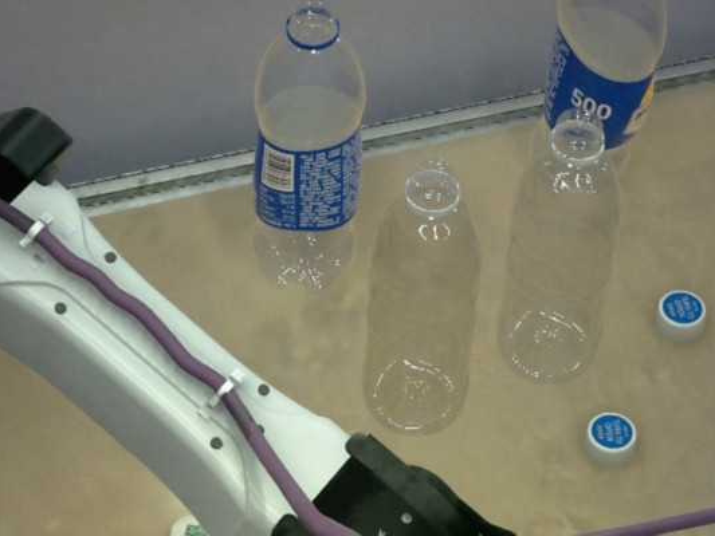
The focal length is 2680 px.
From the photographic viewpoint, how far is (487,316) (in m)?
1.67

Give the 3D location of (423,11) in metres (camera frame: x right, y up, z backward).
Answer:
(0.043, 0.169, -1.763)

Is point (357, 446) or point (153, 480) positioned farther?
point (153, 480)

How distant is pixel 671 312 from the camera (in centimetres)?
165.8

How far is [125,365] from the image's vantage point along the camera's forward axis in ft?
3.65

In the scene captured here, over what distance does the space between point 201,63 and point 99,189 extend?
0.11 m

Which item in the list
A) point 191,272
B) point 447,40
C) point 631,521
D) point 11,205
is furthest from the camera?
point 447,40

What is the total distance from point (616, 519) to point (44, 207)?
55.8 cm

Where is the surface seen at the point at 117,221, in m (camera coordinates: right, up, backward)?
(-0.153, 0.029, -1.707)

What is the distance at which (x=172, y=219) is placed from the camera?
1.71 metres

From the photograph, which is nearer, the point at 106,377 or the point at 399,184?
the point at 106,377

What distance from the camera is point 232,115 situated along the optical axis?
1784mm

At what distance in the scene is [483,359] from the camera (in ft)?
5.41

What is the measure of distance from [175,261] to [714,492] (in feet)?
1.21

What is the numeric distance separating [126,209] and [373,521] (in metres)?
0.63

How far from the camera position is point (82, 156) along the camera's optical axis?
1768mm

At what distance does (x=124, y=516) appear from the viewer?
5.135ft
